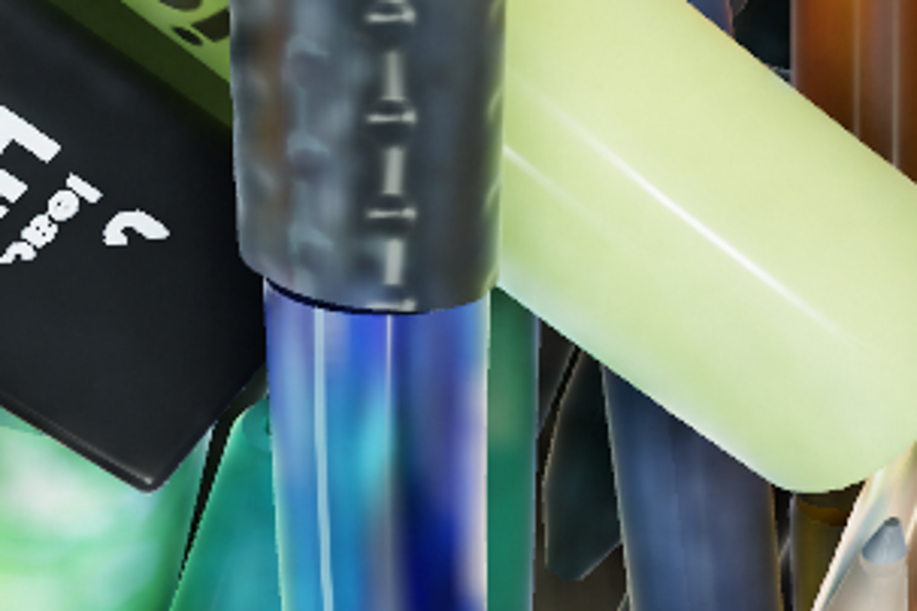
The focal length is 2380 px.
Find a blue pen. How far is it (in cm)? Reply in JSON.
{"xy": [410, 131], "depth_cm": 9.2}
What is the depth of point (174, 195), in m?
0.109
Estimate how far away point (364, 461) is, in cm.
10.1
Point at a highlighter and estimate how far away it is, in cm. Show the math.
Pixel: (715, 161)
Opposite edges: (560, 332), (772, 72)
Apparent span = √((772 − 560)² + (332 − 72)²) = 335 px
Physical span ≈ 1.6 cm
Distance = focal length × physical span ÷ apparent span = 2380 × 1.6 ÷ 335 = 11.4 cm
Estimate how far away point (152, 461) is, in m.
0.114
